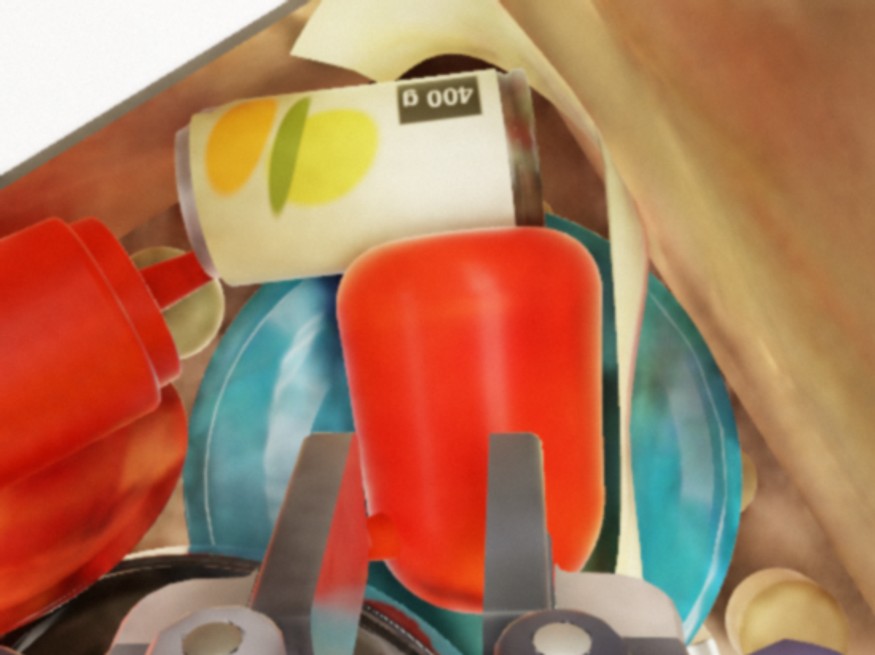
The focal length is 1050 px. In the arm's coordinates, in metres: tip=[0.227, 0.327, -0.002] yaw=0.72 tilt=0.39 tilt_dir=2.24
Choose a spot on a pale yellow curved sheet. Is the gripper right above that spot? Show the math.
Pale yellow curved sheet: at (356, 45)
Where the gripper would land: (435, 482)
Error right in the image ~ -0.015 m
Error up in the image ~ 0.071 m
Image right, in the arm's axes = (cos(yaw), sin(yaw)) = (cos(0.72), sin(0.72)) = (0.752, 0.659)
Image up, in the arm's axes = (-sin(yaw), cos(yaw)) = (-0.659, 0.752)
Move = error right * image right + error up * image up = -0.015 * (0.752, 0.659) + 0.071 * (-0.659, 0.752) = (-0.058, 0.044) m
Goal = tip + move = (0.227, 0.327) + (-0.058, 0.044) = (0.169, 0.371) m
Length of the move = sqrt((-0.058)**2 + 0.044**2) = 0.073 m
Lined up (within 0.02 m)? 0.073 >= 0.02, so no
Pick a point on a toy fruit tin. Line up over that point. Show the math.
Toy fruit tin: at (338, 203)
Where the gripper would land: (435, 482)
Error right in the image ~ -0.015 m
Error up in the image ~ 0.042 m
Image right, in the arm's axes = (cos(yaw), sin(yaw)) = (cos(0.72), sin(0.72)) = (0.752, 0.659)
Image up, in the arm's axes = (-sin(yaw), cos(yaw)) = (-0.659, 0.752)
Move = error right * image right + error up * image up = -0.015 * (0.752, 0.659) + 0.042 * (-0.659, 0.752) = (-0.039, 0.022) m
Goal = tip + move = (0.227, 0.327) + (-0.039, 0.022) = (0.188, 0.349) m
Length of the move = sqrt((-0.039)**2 + 0.022**2) = 0.045 m
Already lined up (within 0.02 m)? 0.045 >= 0.02, so no
